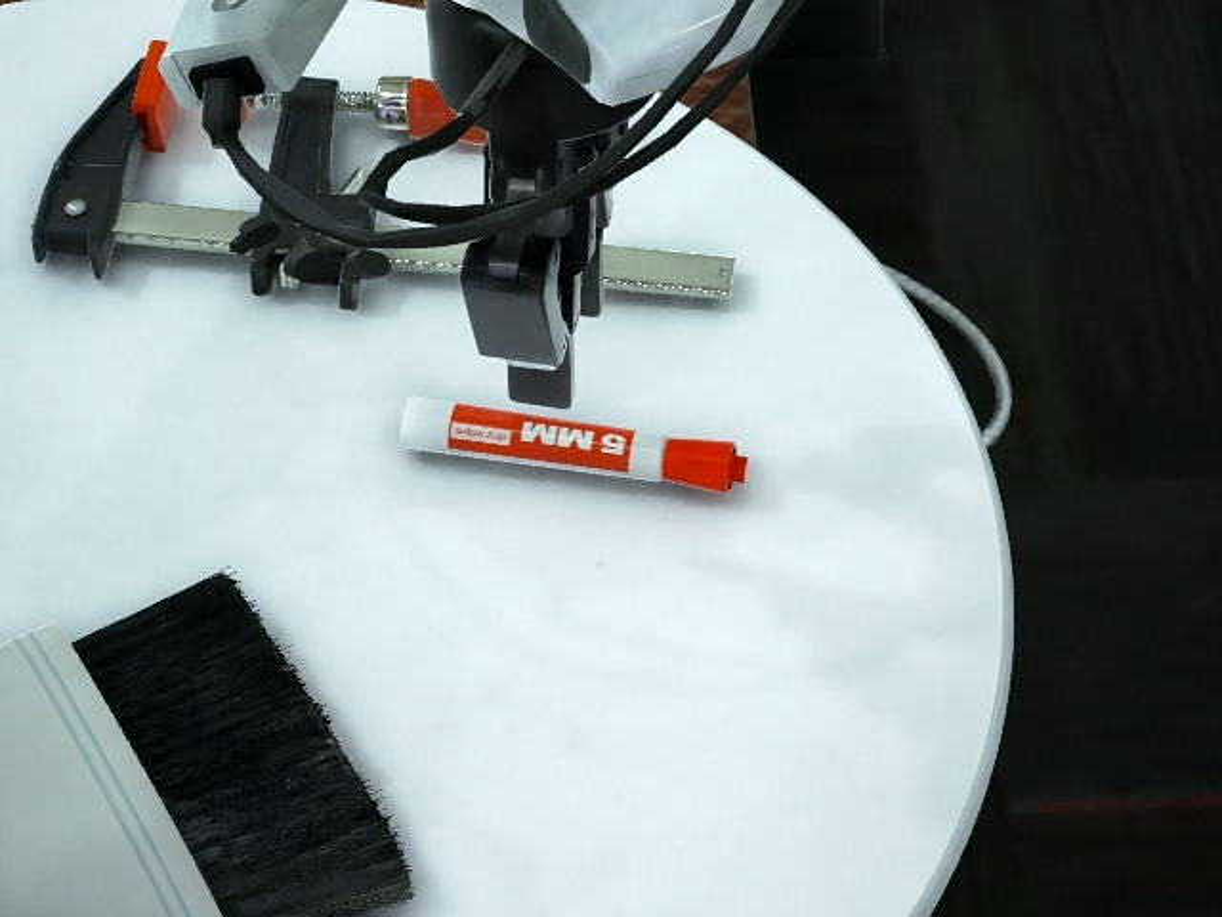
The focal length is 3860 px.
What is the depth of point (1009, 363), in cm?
239.7
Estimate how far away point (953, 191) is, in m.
2.507
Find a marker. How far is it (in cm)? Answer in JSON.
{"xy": [548, 446], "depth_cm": 133.0}
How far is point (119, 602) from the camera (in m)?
1.306
